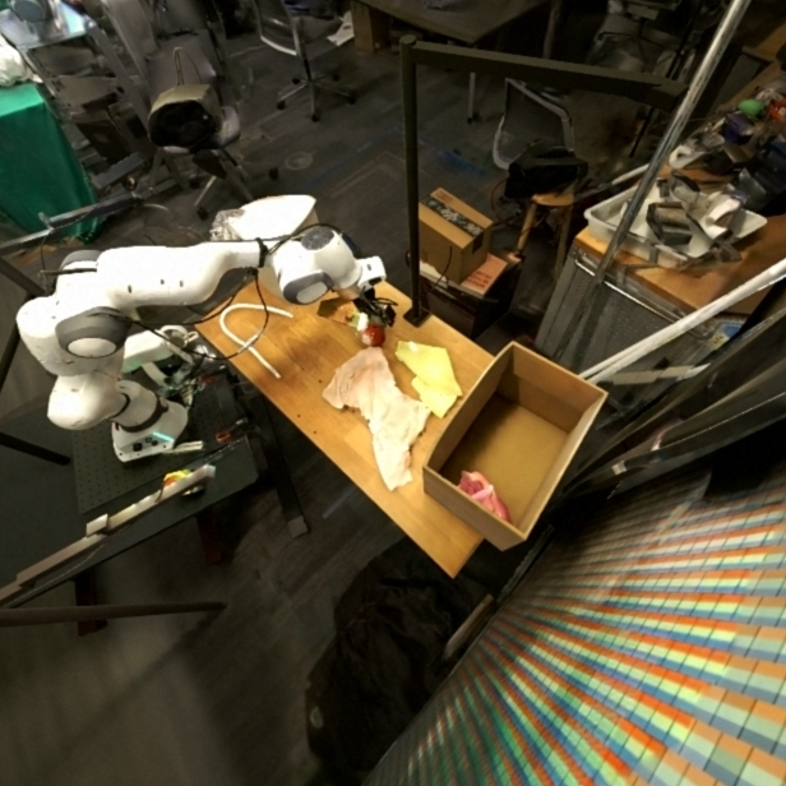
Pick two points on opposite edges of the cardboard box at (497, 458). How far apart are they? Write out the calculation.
Real size: about 46.9 cm
Edge pixels: (462, 521), (553, 362)
Apparent size = sqrt((553 - 462)^2 + (521 - 362)^2) = 183 px
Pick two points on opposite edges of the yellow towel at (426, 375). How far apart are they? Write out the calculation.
Real size: about 14.1 cm
Edge pixels: (412, 384), (450, 363)
Apparent size = sqrt((450 - 412)^2 + (384 - 363)^2) = 43 px
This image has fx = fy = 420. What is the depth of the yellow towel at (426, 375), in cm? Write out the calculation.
Depth = focal length * real size / apparent size = 420 * 14.1 / 43 = 137.7 cm
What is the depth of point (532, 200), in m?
1.920
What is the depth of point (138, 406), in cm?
112.4
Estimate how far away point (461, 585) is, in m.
1.826
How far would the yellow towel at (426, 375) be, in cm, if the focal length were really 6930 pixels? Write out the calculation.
Depth = focal length * real size / apparent size = 6930 * 14.1 / 43 = 2272.4 cm
